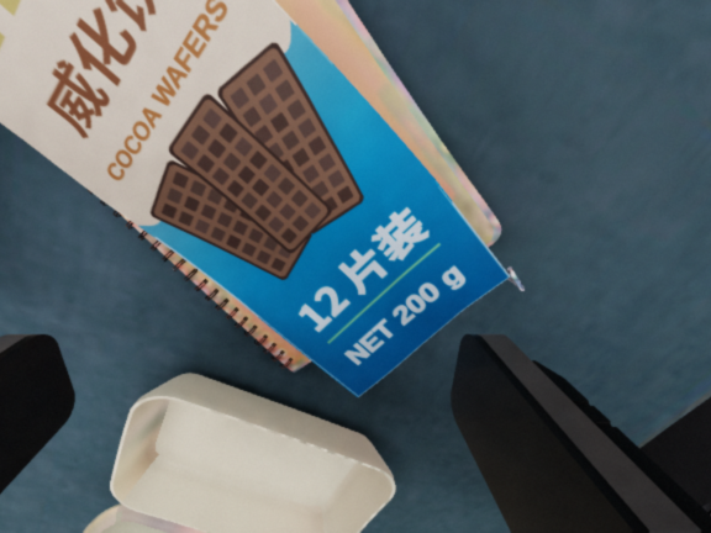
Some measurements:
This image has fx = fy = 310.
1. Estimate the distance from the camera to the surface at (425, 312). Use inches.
5.7
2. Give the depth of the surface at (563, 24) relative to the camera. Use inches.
6.0
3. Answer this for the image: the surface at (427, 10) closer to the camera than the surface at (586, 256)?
Yes
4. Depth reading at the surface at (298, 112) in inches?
4.2
